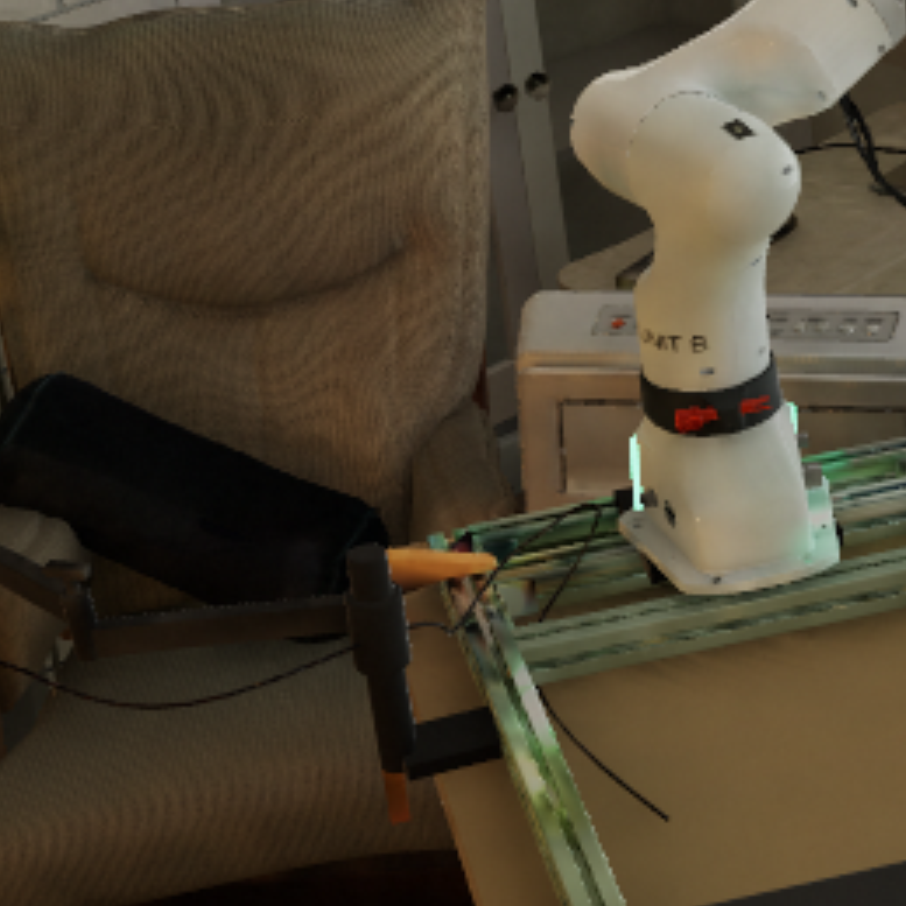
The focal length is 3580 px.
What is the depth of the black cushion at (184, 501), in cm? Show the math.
Real size ≈ 15.8 cm
Edge pixels: (152, 576), (210, 441)
Apparent size = √((210 − 152)² + (576 − 441)²) = 147 px
Distance = focal length × real size ÷ apparent size = 3580 × 15.8 ÷ 147 = 384.8 cm
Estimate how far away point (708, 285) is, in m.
2.973
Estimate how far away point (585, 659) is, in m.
2.973
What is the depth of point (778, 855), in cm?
270.7
